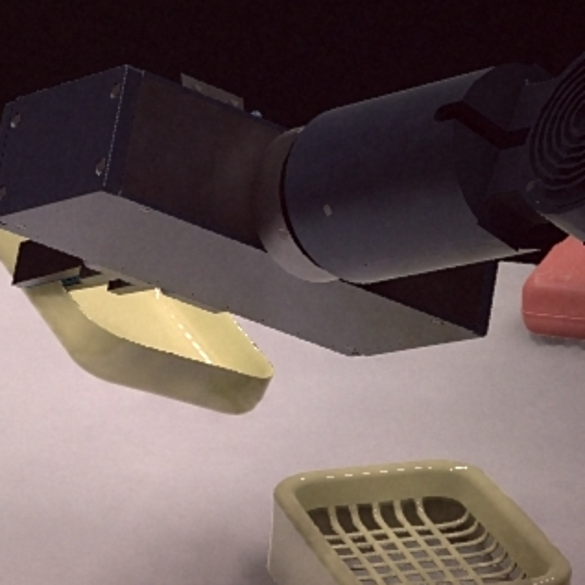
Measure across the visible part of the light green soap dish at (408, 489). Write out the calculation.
True span ≈ 10.0 cm
Opposite edges: (271, 525), (536, 525)
Apparent span = 536 − 271 = 265 px
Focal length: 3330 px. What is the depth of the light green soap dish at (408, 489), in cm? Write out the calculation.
Depth = focal length × true span ÷ apparent span = 3330 × 10.0 ÷ 265 = 125.7 cm
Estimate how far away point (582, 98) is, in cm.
97.1
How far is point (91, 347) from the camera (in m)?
1.183
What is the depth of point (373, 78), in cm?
260.7
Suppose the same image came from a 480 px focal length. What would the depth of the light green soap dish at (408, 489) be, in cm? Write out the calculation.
Depth = focal length × true span ÷ apparent span = 480 × 10.0 ÷ 265 = 18.1 cm
